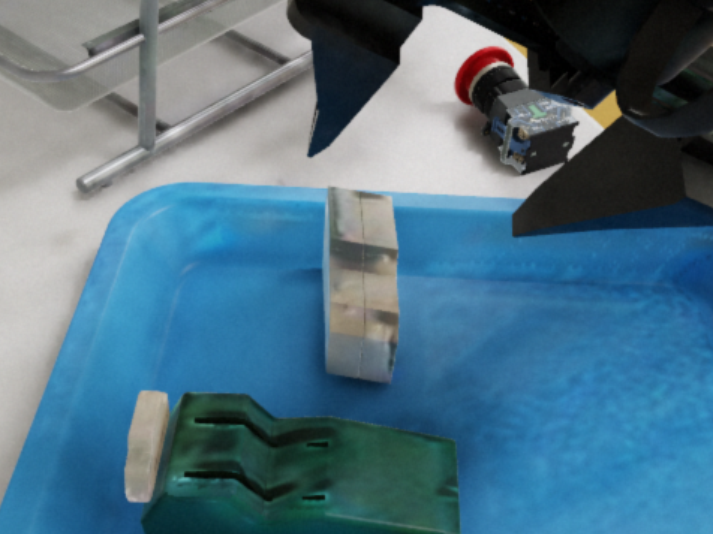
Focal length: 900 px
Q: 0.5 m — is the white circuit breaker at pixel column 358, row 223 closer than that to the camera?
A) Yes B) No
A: A) Yes
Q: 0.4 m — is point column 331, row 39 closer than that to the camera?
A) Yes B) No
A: A) Yes
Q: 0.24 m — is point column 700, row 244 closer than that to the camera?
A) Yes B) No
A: B) No
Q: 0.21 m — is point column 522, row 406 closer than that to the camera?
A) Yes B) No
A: B) No
